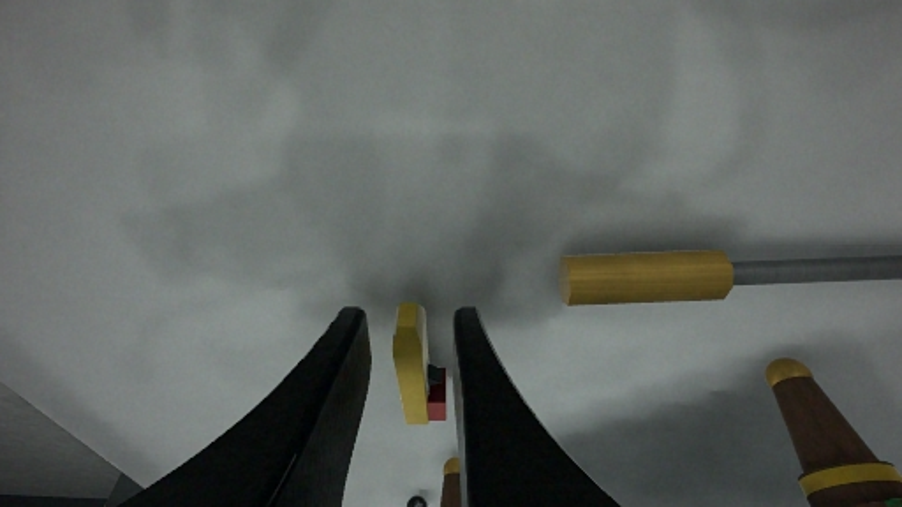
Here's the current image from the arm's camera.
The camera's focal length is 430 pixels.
Looking at this frame, should the TCP go left to align with point [409, 504]? Reply YES or NO.
=> YES
State the distance between the gripper fingertips and point [784, 367]. Report lengths in centimeters.
=> about 12.2 cm
Is point [434, 389] less than 2 cm away from the gripper tips or not? Reply YES or NO.
=> NO
would 2.3 cm of forward travel leave the gripper short of point [409, 504]
Reply YES or NO.
=> YES
